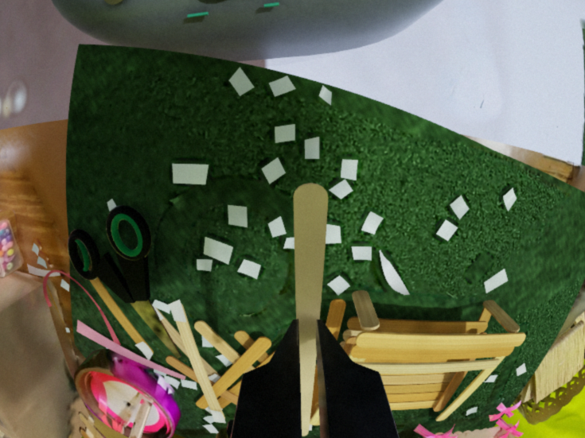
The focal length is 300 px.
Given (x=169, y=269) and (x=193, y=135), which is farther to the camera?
(x=169, y=269)

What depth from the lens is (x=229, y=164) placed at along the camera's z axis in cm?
16.2

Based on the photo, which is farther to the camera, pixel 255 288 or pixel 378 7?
pixel 378 7

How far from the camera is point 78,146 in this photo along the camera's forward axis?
16.2cm

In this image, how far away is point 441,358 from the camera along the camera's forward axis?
0.145 meters

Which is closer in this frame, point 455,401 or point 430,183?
point 430,183

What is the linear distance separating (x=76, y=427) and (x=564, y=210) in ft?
1.627

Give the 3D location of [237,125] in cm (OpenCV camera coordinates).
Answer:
(-2.9, -5.0, 15.6)

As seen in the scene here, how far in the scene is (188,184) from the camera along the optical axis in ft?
0.544

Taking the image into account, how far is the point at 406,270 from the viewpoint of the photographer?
0.173m

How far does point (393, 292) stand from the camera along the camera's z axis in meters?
0.177

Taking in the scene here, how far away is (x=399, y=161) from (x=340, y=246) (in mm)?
58

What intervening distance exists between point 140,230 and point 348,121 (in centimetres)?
13.4

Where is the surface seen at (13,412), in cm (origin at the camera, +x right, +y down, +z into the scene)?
(-22.9, 15.7, 13.6)

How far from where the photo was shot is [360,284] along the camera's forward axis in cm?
17.7

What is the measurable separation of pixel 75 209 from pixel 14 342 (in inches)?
5.01

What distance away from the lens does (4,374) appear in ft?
0.450
